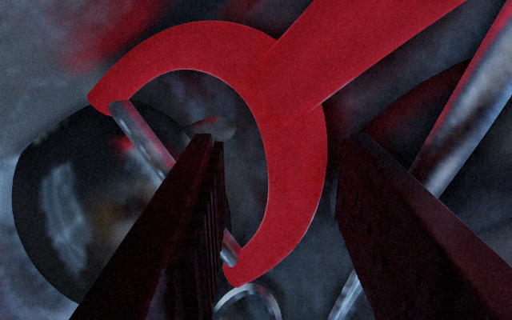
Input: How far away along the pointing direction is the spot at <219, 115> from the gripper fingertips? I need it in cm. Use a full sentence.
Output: For the fingertips to be even with the spot at <219, 115>, the arm must advance 2.7 centimeters.
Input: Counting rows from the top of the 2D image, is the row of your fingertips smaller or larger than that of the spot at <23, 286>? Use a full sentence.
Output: The row number is smaller for the fingertips.
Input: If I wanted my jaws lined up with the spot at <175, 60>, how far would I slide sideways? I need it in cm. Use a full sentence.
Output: The arm's lateral step to align the jaws with the spot at <175, 60> is 2.5 centimeters left.
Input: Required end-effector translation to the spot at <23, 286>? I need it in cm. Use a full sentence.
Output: Expressed in the hand's own frame, the displacement to the spot at <23, 286> is 8.3 centimeters left, 4.6 centimeters down and 1.2 centimeters forward.
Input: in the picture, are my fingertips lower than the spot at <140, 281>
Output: No.
